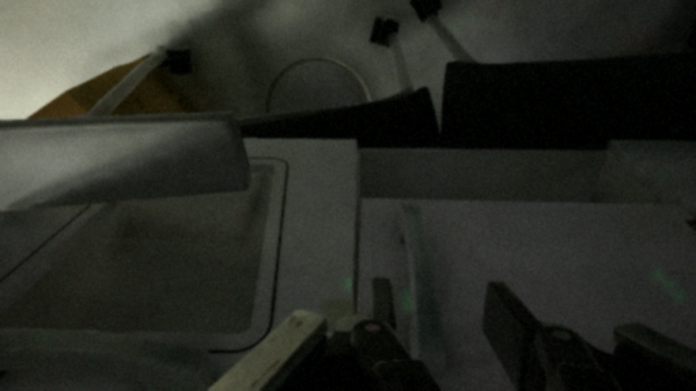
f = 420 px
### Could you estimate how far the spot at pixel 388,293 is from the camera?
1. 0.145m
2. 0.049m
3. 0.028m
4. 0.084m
1

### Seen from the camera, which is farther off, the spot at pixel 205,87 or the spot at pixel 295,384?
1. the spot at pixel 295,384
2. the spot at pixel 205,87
2

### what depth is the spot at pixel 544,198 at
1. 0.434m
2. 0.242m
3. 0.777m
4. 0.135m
1

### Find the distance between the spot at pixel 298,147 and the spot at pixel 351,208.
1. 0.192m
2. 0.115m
2

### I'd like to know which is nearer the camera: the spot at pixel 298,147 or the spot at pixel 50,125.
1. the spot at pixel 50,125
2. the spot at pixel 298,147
1

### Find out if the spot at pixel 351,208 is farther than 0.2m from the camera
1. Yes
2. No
1

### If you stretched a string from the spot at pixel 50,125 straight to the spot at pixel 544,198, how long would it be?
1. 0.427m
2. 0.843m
1

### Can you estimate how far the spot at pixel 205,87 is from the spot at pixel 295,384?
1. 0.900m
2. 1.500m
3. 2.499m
1

